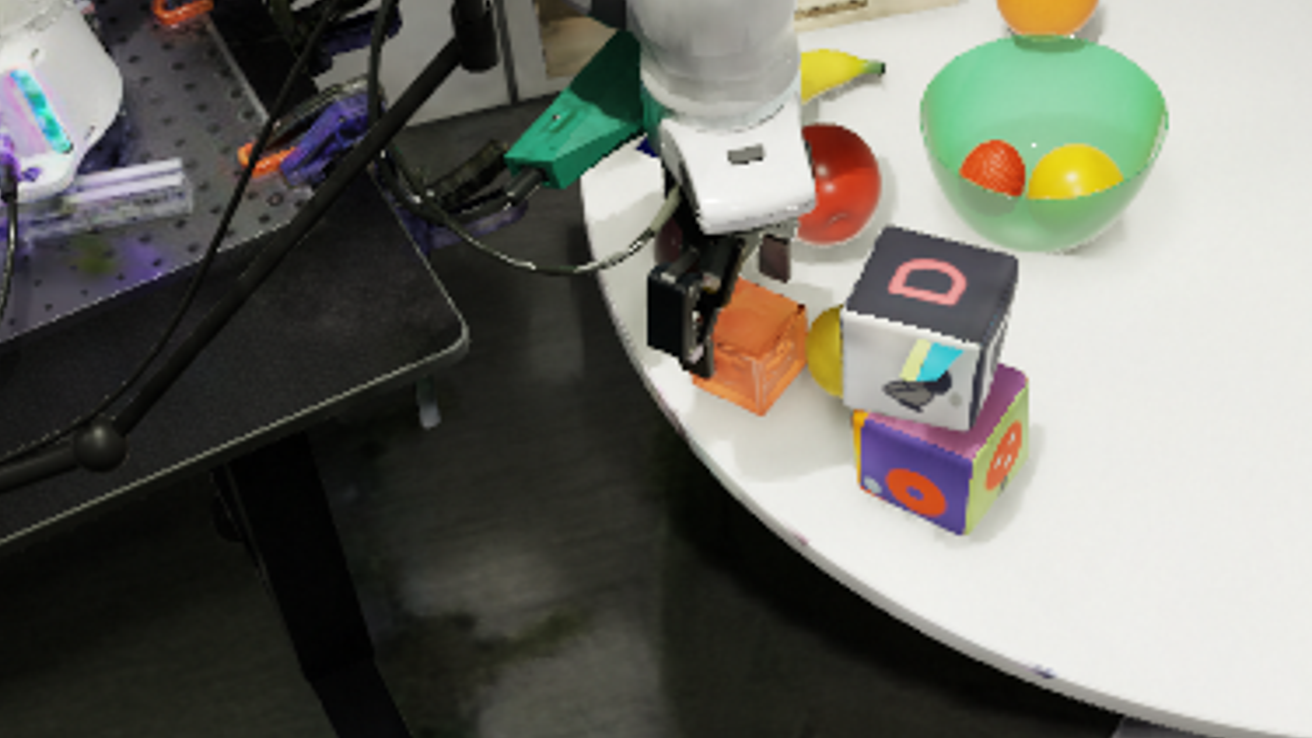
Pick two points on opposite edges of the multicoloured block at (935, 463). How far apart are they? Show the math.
True size: about 10.2 cm
Edges: (861, 489), (1027, 432)
Apparent size = sqrt((1027 - 861)^2 + (489 - 432)^2) = 176 px
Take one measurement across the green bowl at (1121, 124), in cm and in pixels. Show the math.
True size: about 14.8 cm
Edges: (924, 143), (1164, 143)
Apparent size = 1164 - 924 = 240 px
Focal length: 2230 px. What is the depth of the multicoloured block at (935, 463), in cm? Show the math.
Depth = focal length * true size / apparent size = 2230 * 10.2 / 176 = 129.2 cm
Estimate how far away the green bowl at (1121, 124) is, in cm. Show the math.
Depth = focal length * true size / apparent size = 2230 * 14.8 / 240 = 137.5 cm
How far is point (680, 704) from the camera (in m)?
2.131
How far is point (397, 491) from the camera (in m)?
2.345
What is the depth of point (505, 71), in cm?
265.0
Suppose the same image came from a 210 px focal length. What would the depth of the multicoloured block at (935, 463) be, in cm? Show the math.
Depth = focal length * true size / apparent size = 210 * 10.2 / 176 = 12.2 cm
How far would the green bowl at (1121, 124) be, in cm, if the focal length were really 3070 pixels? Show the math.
Depth = focal length * true size / apparent size = 3070 * 14.8 / 240 = 189.3 cm
